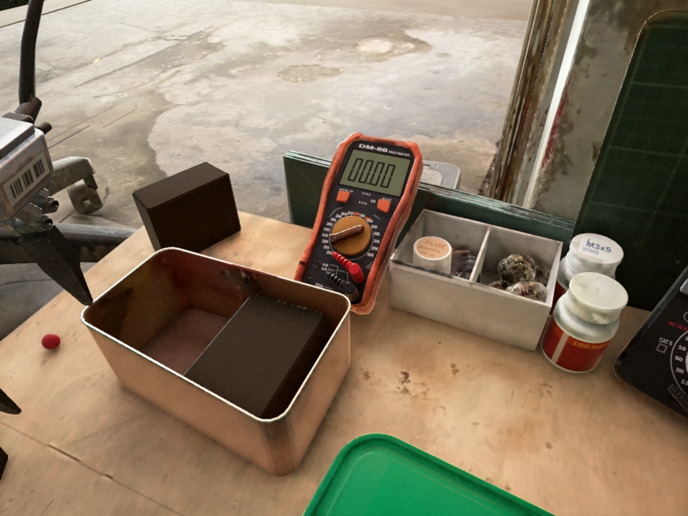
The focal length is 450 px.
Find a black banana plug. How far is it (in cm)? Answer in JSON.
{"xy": [344, 285], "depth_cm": 40.9}
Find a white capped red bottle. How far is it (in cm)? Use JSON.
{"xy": [574, 347], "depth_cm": 38.2}
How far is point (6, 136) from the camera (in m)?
0.185
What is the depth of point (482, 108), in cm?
119.6
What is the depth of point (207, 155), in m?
1.030
